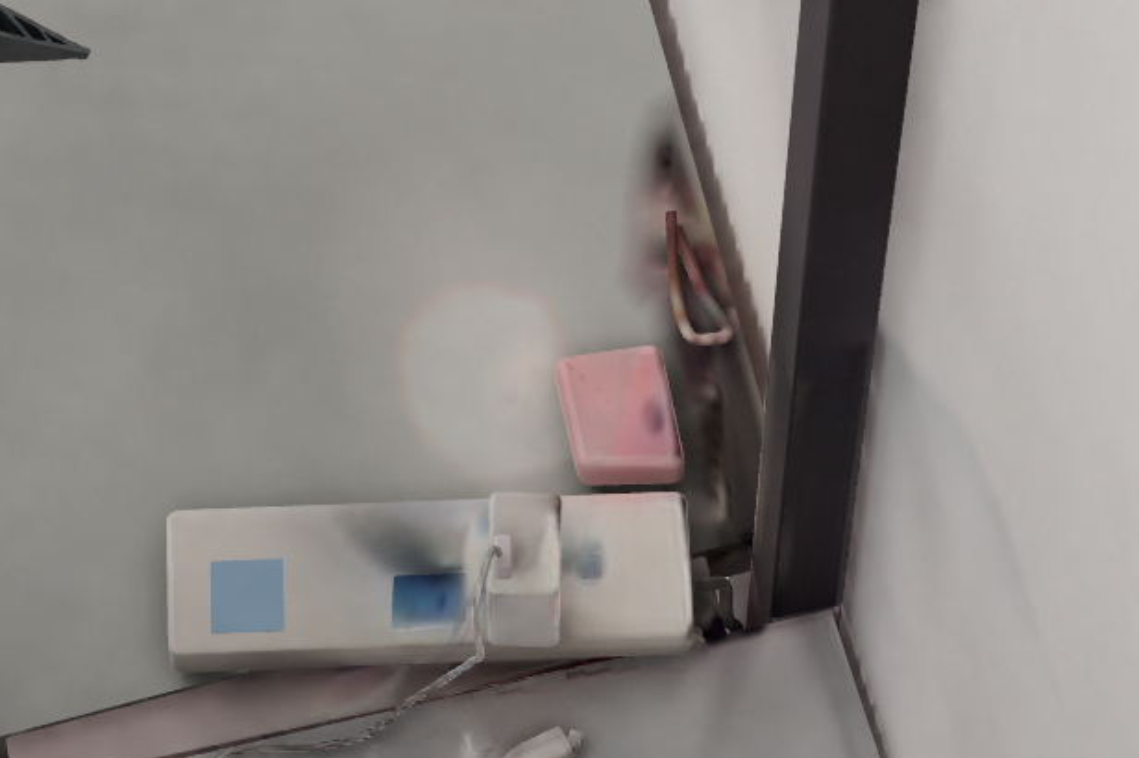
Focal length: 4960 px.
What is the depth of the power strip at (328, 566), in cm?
206.9
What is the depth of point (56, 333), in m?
2.13
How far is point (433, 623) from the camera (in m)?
2.04
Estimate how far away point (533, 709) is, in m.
2.05
